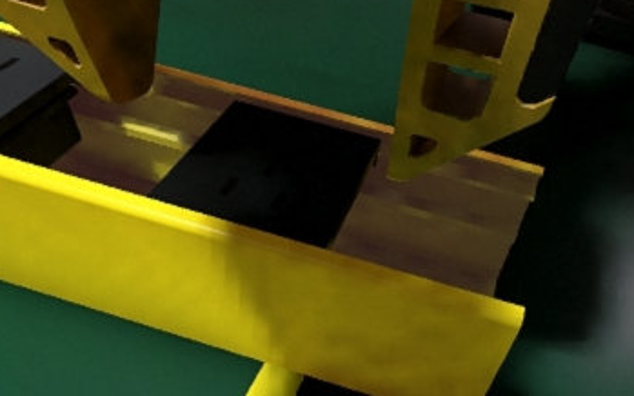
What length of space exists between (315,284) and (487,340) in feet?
0.13

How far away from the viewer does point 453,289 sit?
0.10 metres

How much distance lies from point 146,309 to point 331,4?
0.23 meters

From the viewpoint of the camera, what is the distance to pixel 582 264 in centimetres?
17.5

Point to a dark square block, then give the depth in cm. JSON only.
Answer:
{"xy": [302, 166], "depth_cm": 13.7}

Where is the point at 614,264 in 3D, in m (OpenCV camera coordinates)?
(0.108, 0.024, 0.175)

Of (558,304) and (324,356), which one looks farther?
(558,304)

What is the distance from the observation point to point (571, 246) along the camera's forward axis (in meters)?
0.18

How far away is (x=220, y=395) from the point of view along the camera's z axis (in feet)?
0.46

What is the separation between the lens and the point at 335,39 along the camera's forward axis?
29.0 centimetres

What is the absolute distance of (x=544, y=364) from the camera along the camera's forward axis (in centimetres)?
14.6

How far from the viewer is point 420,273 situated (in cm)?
16.9

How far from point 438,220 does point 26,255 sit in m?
0.11

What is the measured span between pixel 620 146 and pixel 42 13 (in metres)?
0.22

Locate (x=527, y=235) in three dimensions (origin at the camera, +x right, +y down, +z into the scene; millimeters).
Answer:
(79, 14, 186)

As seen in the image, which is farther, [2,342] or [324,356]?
[2,342]

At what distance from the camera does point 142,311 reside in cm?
15.1
